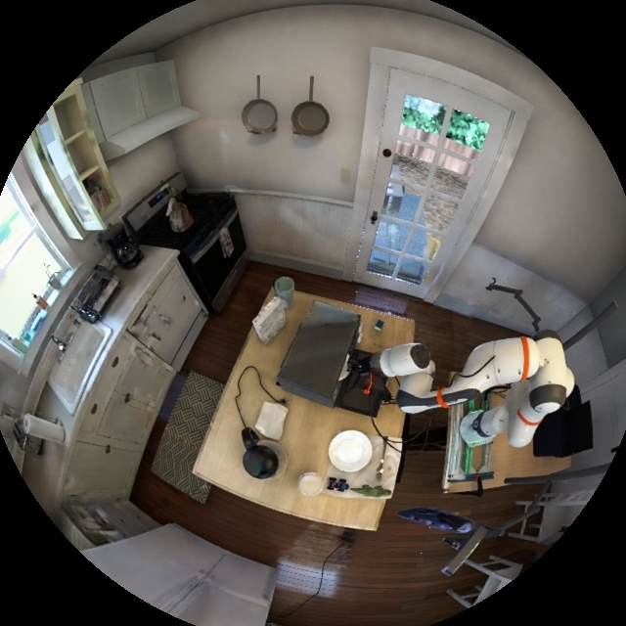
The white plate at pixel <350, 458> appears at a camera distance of 77.5 centimeters.
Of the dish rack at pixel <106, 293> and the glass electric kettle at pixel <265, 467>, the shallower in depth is the glass electric kettle.
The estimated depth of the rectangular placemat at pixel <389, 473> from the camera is 73.2 centimeters.
